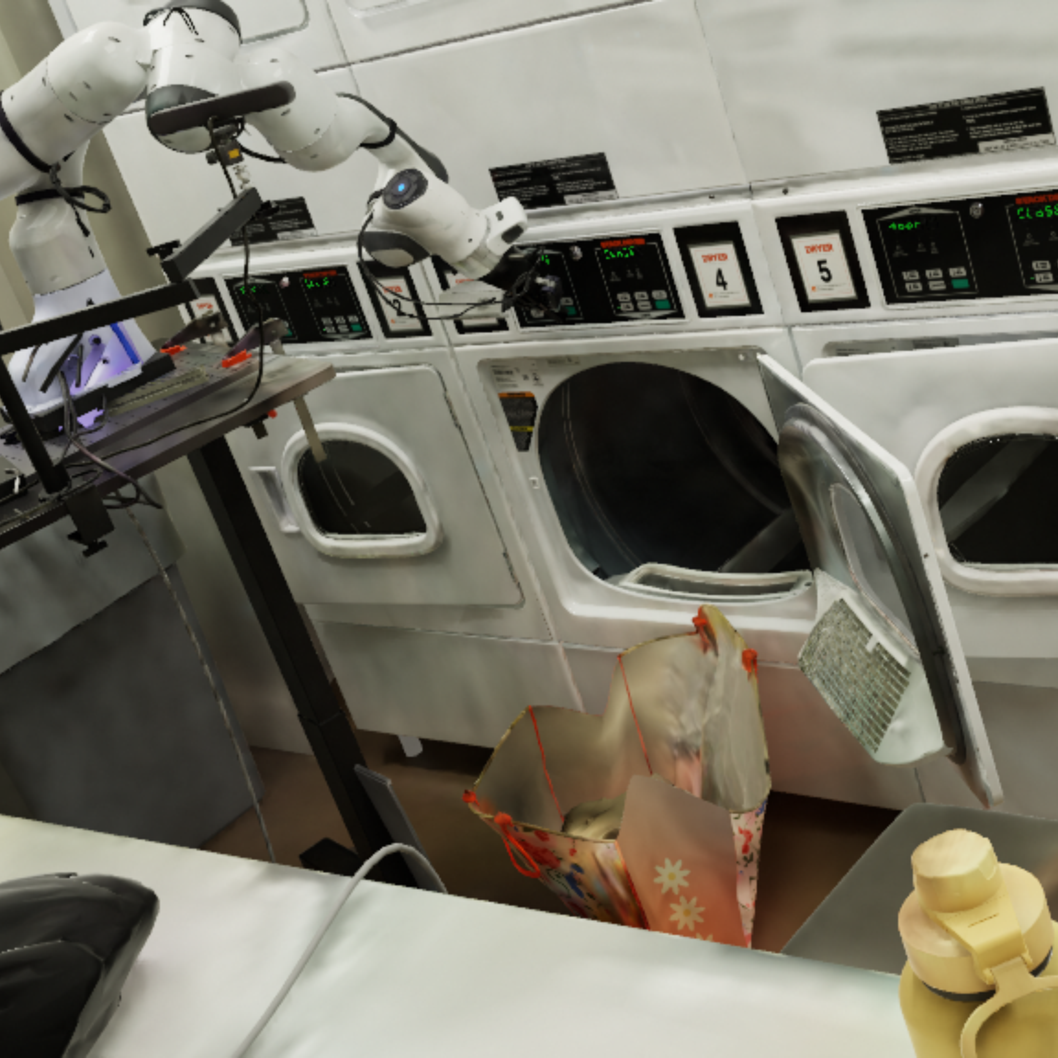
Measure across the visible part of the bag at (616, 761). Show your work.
True size ≈ 44.5 cm
Opposite edges: (496, 746), (771, 781)
Apparent size = √((771 − 496)² + (781 − 746)²) = 277 px
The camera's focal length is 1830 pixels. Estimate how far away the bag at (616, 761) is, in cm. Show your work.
Distance = focal length × true size ÷ apparent size = 1830 × 44.5 ÷ 277 = 294.0 cm
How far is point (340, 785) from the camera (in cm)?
295.8
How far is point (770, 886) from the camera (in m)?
2.956
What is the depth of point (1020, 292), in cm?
228.5
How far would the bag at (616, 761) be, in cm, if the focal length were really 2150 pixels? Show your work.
Distance = focal length × true size ÷ apparent size = 2150 × 44.5 ÷ 277 = 345.4 cm
